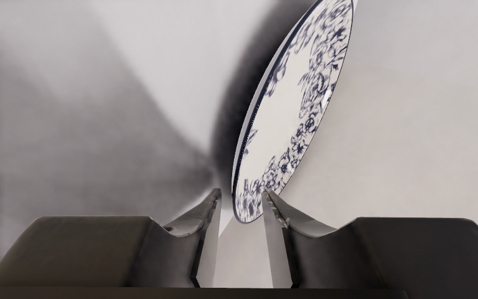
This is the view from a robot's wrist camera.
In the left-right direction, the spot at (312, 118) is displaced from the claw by 3.9 in to the right.
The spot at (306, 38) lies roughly 4.9 in from the fingertips.
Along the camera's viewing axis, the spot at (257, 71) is 5.6 in out.
